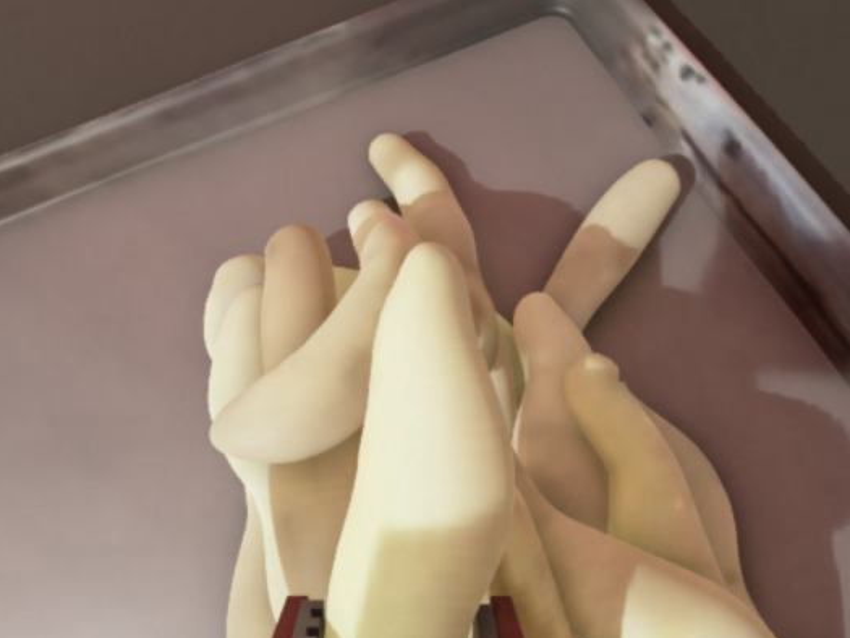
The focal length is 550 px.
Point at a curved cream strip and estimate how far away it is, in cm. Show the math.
Pixel: (412, 619)
Edge pixels: (353, 493), (512, 516)
Size in the image = sqrt((512 - 353)**2 + (516 - 493)**2) = 161 px
Physical size ~ 2.5 cm
Depth = focal length * physical size / size in the image = 550 * 2.5 / 161 = 8.5 cm
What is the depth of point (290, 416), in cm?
14.3
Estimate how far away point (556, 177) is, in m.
0.264
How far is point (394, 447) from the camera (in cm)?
8.4
